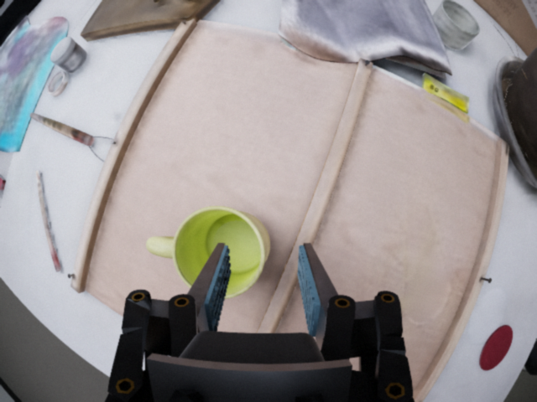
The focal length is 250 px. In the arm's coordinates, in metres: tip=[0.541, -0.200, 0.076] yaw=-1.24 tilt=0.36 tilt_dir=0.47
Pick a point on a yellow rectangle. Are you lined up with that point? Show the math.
Yellow rectangle: pixel (445, 91)
Spot straight below the gripper: (271, 242)
Gap right in the image ≈ 0.267 m
Gap up in the image ≈ 0.215 m
Image right, in the arm's axes = (cos(yaw), sin(yaw)) = (cos(-1.24), sin(-1.24)) = (0.325, -0.946)
Image up, in the arm's axes = (-sin(yaw), cos(yaw)) = (0.946, 0.325)
Move = gap right × image right + gap up × image up = 0.267 × (0.325, -0.946) + 0.215 × (0.946, 0.325) = (0.290, -0.183) m
Target = tip + move = (0.541, -0.200) + (0.290, -0.183) = (0.831, -0.383) m
Length of the move = √(0.290² + (-0.183)²) = 0.343 m
Lined up (within 0.02 m)? 0.343 ≥ 0.02, so no
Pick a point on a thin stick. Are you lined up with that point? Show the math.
Thin stick: pixel (53, 252)
Spot straight below the gripper: (271, 242)
Gap right in the image ≈ -0.363 m
Gap up in the image ≈ -0.035 m
Image right, in the arm's axes = (cos(yaw), sin(yaw)) = (cos(-1.24), sin(-1.24)) = (0.325, -0.946)
Image up, in the arm's axes = (-sin(yaw), cos(yaw)) = (0.946, 0.325)
Move = gap right × image right + gap up × image up = -0.363 × (0.325, -0.946) + (-0.035) × (0.946, 0.325) = (-0.151, 0.332) m
Target = tip + move = (0.541, -0.200) + (-0.151, 0.332) = (0.390, 0.132) m
Length of the move = √((-0.151)² + 0.332²) = 0.365 m
Lined up (within 0.02 m)? 0.365 ≥ 0.02, so no
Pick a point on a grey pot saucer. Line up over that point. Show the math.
Grey pot saucer: pixel (508, 136)
Spot straight below the gripper: (271, 242)
Gap right in the image ≈ 0.368 m
Gap up in the image ≈ 0.143 m
Image right, in the arm's axes = (cos(yaw), sin(yaw)) = (cos(-1.24), sin(-1.24)) = (0.325, -0.946)
Image up, in the arm's axes = (-sin(yaw), cos(yaw)) = (0.946, 0.325)
Move = gap right × image right + gap up × image up = 0.368 × (0.325, -0.946) + 0.143 × (0.946, 0.325) = (0.255, -0.302) m
Target = tip + move = (0.541, -0.200) + (0.255, -0.302) = (0.796, -0.502) m
Length of the move = √(0.255² + (-0.302)²) = 0.395 m
Lined up to begin with (within 0.02 m)? 0.395 ≥ 0.02, so no
